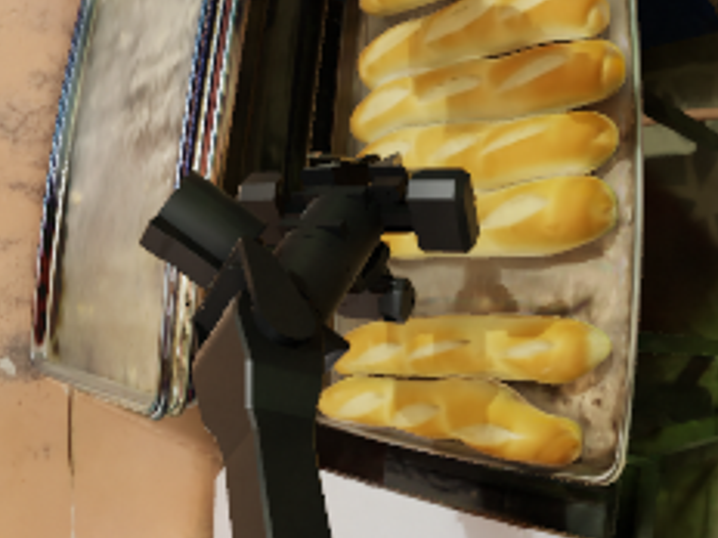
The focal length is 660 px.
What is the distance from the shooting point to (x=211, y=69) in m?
0.65

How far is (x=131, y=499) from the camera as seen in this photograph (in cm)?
103.8

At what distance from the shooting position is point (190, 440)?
1125mm

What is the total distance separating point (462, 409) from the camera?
0.67 meters

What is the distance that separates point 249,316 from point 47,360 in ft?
2.42

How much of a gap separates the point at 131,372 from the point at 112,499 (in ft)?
1.41

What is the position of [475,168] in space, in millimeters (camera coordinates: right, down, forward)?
(121, -107, 687)

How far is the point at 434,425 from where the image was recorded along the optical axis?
2.318ft

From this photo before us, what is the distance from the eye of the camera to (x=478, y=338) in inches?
26.01

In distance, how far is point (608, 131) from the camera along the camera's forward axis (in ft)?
1.96

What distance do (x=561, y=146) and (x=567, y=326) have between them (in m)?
0.17

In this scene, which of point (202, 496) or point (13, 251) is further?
point (202, 496)

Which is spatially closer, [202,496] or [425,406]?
[425,406]

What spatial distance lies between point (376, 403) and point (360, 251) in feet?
1.19

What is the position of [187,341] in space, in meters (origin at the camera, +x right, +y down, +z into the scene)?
(-0.170, 0.070, 0.638)

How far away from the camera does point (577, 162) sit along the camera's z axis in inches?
24.18
